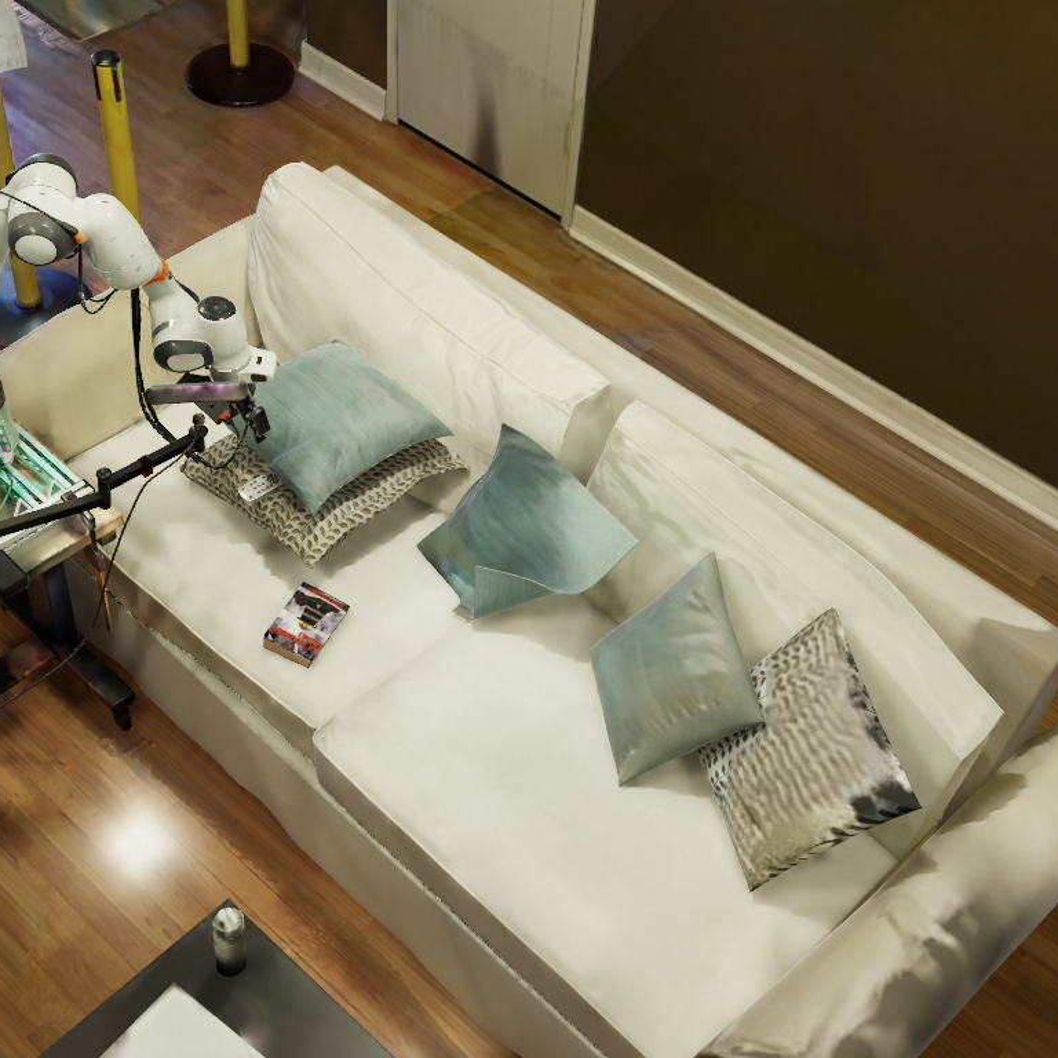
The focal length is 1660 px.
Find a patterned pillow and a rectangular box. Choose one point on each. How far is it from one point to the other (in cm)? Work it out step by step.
Patterned pillow: pixel (825, 723), depth ≈ 299.3 cm
Rectangular box: pixel (318, 612), depth ≈ 340.6 cm
Difference across the image ≈ 96.9 cm
Depth difference = 340.6 − 299.3 = 41.3 cm
Total distance = √(difference across the image² + depth difference²) = √(96.9² + 41.3²) = 105.3 cm
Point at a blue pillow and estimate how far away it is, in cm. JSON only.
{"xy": [685, 678], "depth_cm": 313.3}
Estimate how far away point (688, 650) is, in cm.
314.7
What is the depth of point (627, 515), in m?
3.360
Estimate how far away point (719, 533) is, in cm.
324.2
